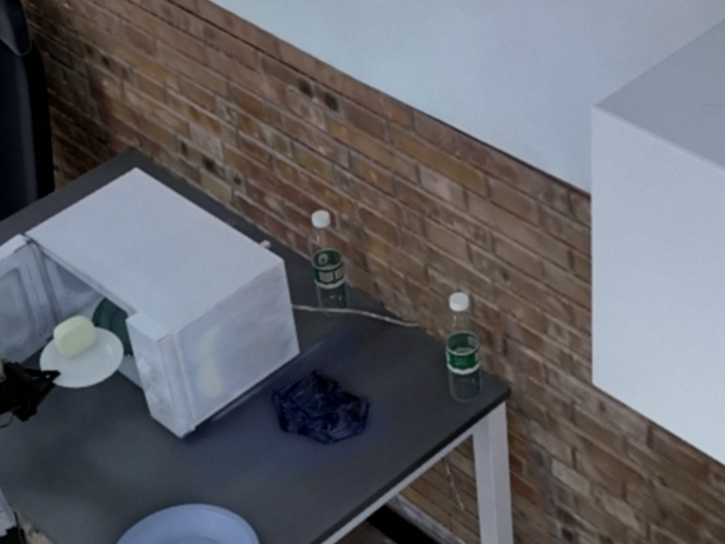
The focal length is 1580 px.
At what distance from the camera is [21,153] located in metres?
3.781

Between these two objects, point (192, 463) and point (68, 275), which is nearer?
point (192, 463)

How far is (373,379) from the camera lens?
3.051m

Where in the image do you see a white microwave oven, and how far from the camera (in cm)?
(200, 314), 284.8 cm

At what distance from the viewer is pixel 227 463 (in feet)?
9.574

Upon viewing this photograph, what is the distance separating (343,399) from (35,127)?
1128mm

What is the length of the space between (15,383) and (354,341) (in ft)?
2.198

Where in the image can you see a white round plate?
(91,373)

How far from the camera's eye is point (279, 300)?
298.2 cm

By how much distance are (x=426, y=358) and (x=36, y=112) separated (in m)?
1.148

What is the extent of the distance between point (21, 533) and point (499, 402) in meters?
0.924

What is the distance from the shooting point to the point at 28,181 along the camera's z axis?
12.430ft

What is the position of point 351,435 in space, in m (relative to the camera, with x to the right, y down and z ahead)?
(-0.021, 0.306, 2.936)

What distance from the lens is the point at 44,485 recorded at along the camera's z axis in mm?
2923

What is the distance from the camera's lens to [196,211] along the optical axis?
121.27 inches

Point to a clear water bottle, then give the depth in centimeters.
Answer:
[336,296], 316.5 centimeters

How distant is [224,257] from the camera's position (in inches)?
116.67

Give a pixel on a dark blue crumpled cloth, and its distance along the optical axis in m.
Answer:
(323, 401), 2.969 m

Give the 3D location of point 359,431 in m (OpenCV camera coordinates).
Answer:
(-0.005, 0.298, 2.940)
